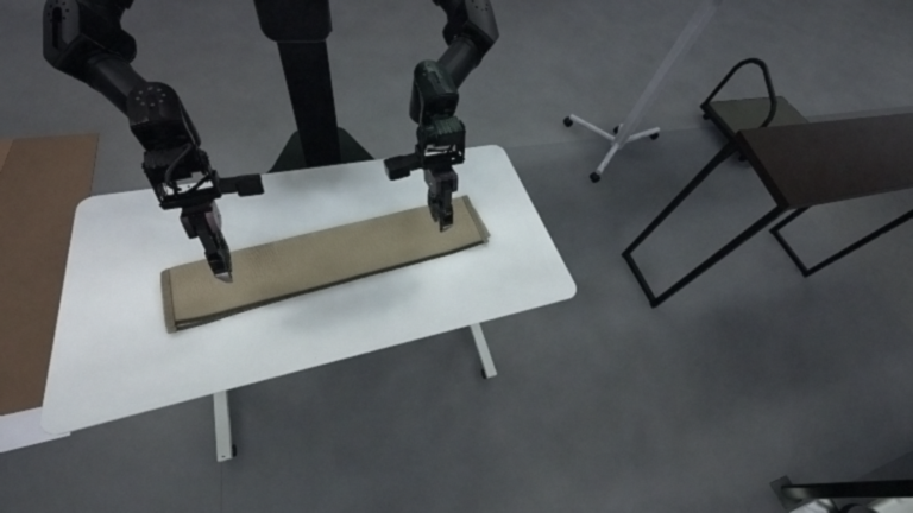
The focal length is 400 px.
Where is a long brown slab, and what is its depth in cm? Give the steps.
Position in the image: (289, 276)
Edges: (162, 302), (481, 218)
Apparent size = √((481 − 162)² + (302 − 218)²) = 330 px
Actual size ≈ 80.4 cm
Distance = focal length × actual size ÷ apparent size = 400 × 80.4 ÷ 330 = 97.5 cm
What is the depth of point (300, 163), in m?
1.77
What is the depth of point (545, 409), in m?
1.70
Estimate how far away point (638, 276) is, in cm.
210.6
